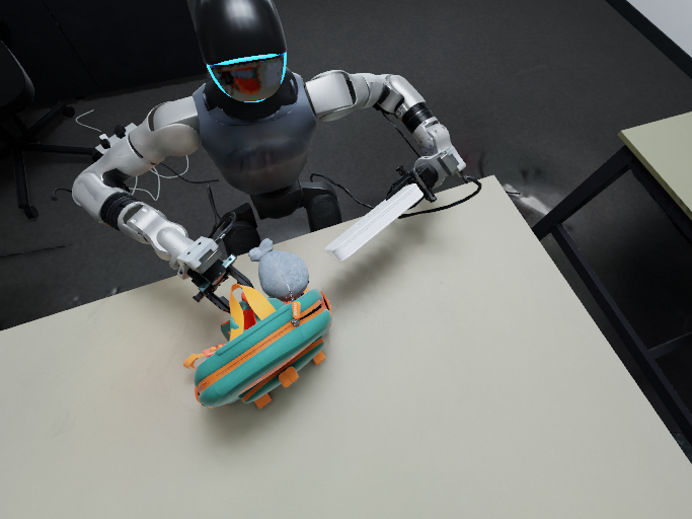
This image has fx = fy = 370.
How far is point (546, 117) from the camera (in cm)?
218.9
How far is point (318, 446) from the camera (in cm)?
66.8
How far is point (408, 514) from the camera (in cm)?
63.2
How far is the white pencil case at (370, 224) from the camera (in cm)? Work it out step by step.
Real span ≈ 20.1 cm
Endpoints: (330, 257), (418, 187)
Apparent span = √((418 - 330)² + (257 - 187)²) = 112 px
Depth = focal length × real span / apparent span = 370 × 20.1 / 112 = 66.4 cm
